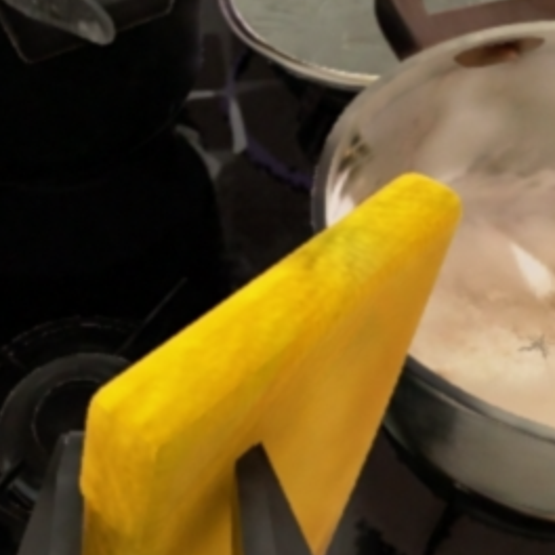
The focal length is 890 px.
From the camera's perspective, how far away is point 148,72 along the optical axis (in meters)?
0.448

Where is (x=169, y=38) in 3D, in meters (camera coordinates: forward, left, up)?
(0.449, 0.056, 0.123)

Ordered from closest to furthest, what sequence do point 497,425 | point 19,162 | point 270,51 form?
1. point 497,425
2. point 19,162
3. point 270,51

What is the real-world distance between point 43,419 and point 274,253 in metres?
0.166

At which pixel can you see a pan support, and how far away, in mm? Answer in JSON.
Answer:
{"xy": [183, 299], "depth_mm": 445}

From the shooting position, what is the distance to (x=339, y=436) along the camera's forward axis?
0.495ft

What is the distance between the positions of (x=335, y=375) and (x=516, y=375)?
29.7 cm

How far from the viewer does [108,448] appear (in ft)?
0.309

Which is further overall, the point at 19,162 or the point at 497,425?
the point at 19,162

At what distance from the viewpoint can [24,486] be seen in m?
0.397

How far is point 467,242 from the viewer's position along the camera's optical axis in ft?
1.487

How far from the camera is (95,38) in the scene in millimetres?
251

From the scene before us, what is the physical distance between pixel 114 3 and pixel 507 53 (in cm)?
17.2

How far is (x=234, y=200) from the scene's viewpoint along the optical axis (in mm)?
527

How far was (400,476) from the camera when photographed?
43.0cm

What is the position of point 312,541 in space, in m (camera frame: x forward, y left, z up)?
(0.178, -0.006, -0.051)

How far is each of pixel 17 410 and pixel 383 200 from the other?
0.328 metres
